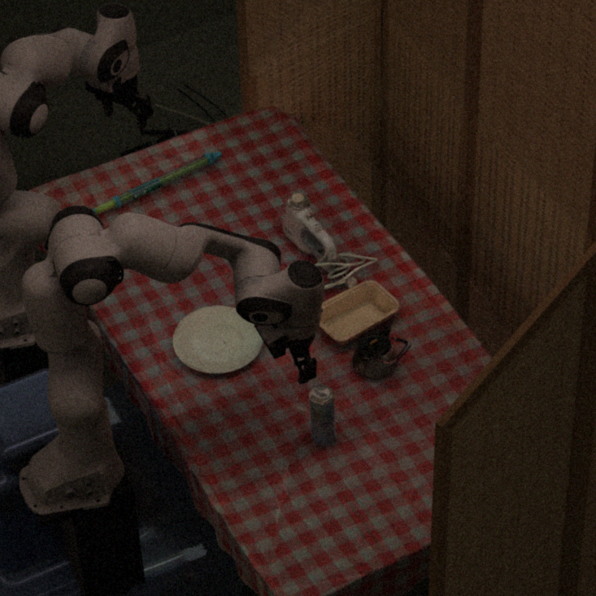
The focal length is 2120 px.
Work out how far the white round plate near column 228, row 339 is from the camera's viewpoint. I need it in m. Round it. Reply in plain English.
The white round plate near column 228, row 339 sits about 4.8 m away.
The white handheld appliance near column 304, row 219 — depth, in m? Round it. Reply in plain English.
Depth: 5.0 m.
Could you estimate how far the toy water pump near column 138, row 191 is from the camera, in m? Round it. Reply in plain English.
Around 5.1 m.
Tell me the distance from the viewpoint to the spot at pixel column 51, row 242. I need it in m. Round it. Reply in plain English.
I'd say 4.1 m.
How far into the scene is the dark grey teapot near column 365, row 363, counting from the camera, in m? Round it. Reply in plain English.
Its depth is about 4.7 m.
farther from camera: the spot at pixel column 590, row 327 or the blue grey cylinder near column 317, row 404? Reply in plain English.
The blue grey cylinder near column 317, row 404, it's more distant.
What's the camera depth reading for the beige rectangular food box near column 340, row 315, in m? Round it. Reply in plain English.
Roughly 4.9 m.
